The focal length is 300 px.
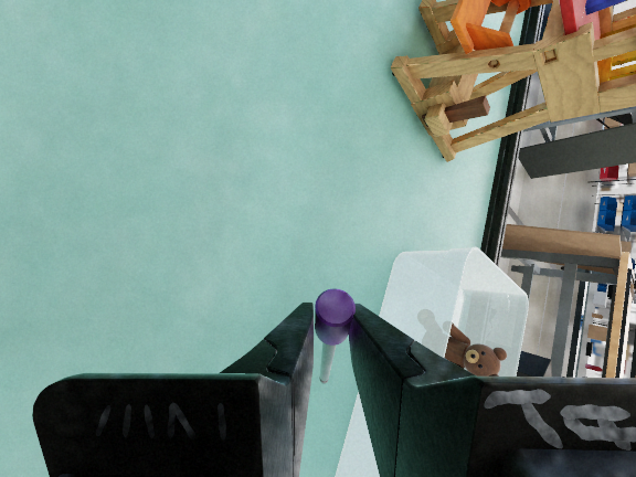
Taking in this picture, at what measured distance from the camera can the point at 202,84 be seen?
15.8cm

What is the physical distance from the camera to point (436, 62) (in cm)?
24.4

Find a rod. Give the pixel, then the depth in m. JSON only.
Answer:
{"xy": [327, 321], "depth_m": 0.093}

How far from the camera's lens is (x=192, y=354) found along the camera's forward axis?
0.163 m

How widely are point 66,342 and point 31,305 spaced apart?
0.022 m

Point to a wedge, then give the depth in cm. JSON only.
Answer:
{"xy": [456, 113], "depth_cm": 26.6}

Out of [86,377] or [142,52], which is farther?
[142,52]

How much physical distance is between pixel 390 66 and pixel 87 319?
0.284 meters

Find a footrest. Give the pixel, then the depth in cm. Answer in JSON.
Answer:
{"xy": [477, 38], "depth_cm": 22.7}

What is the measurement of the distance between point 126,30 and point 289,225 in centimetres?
13.1

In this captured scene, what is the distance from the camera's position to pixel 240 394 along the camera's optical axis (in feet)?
0.117

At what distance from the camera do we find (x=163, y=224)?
149 mm

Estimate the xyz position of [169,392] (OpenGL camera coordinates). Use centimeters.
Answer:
(-1.8, -1.9, -3.5)

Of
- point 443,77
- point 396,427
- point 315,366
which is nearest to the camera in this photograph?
point 396,427

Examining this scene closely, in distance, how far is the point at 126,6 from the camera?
133mm

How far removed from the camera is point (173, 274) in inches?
6.06

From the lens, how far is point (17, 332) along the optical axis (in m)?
0.115

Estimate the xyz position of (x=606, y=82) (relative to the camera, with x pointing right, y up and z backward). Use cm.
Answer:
(20.1, 10.9, -21.9)

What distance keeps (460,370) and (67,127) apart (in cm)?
16.5
